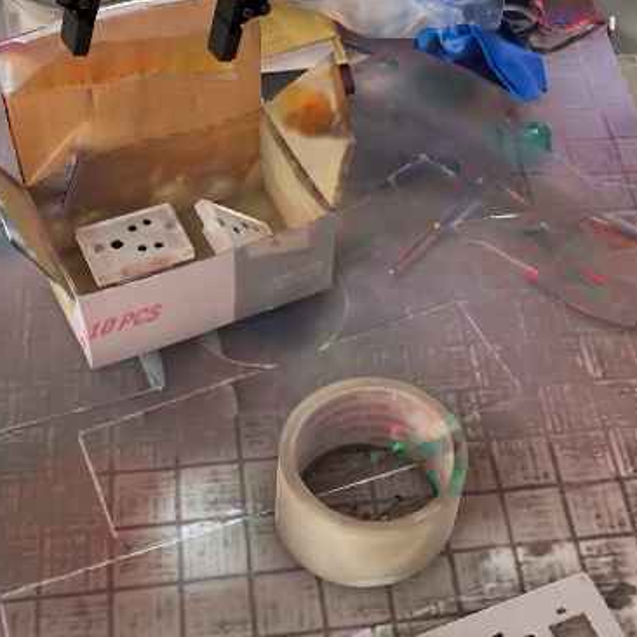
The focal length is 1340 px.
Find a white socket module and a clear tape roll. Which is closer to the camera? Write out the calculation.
White socket module: at (124, 241), depth: about 77.5 cm
Clear tape roll: at (307, 432), depth: about 68.1 cm
Comparison: 68.1 < 77.5
Answer: clear tape roll
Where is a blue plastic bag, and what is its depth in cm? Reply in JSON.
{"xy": [517, 77], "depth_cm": 87.2}
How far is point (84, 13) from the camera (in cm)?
62.9
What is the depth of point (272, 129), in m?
0.796
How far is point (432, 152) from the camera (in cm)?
89.1
